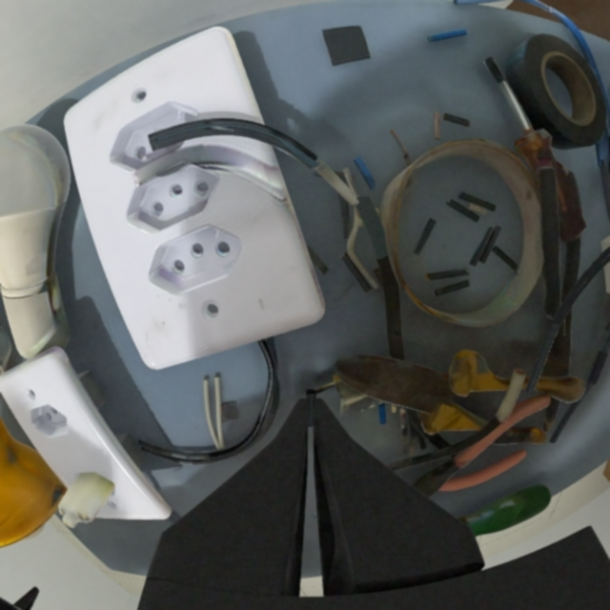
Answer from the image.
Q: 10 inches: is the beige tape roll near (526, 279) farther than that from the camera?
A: no
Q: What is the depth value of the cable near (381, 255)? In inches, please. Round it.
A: 5 inches
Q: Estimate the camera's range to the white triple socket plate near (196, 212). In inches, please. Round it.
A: 4 inches
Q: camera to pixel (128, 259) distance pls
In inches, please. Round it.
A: 4 inches
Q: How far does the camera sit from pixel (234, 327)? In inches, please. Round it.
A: 4 inches
